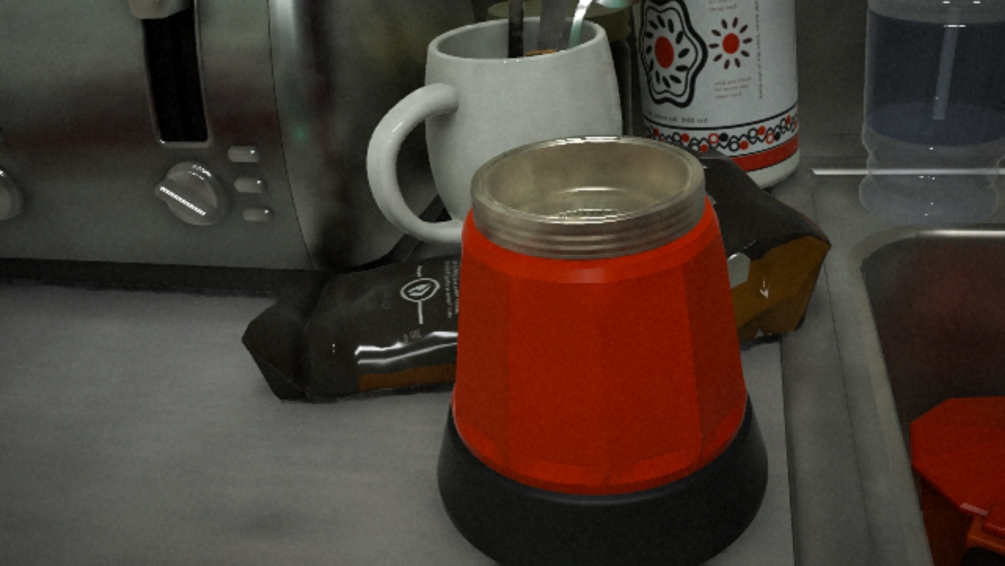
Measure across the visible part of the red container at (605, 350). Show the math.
True span ≈ 8.8 cm
Edge pixels: (457, 350), (739, 350)
Span in pixels = 739 − 457 = 282 px
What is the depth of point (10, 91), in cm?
44.1
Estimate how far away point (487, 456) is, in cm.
28.7
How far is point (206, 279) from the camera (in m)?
0.471
